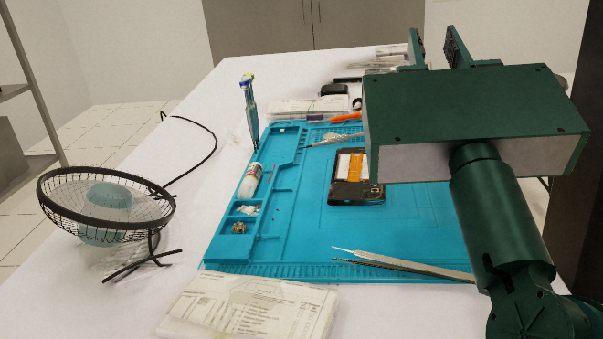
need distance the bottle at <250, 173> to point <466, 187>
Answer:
0.387 m.
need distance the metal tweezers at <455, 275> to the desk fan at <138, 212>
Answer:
0.355 m.
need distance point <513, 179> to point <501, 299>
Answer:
0.080 m.
